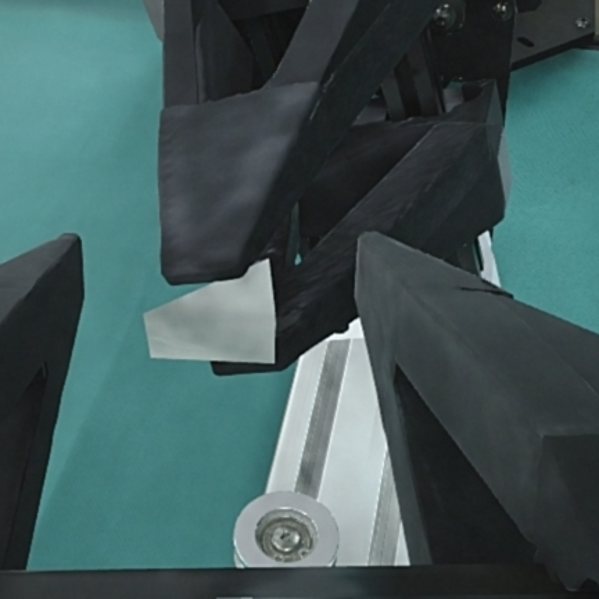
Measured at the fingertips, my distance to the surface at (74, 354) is 321 mm.
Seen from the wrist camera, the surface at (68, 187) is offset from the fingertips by 78 mm left.
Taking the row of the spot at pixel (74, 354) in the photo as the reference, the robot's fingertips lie above it.
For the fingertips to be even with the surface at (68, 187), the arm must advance 348 mm.
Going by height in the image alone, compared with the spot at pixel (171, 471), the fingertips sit higher.
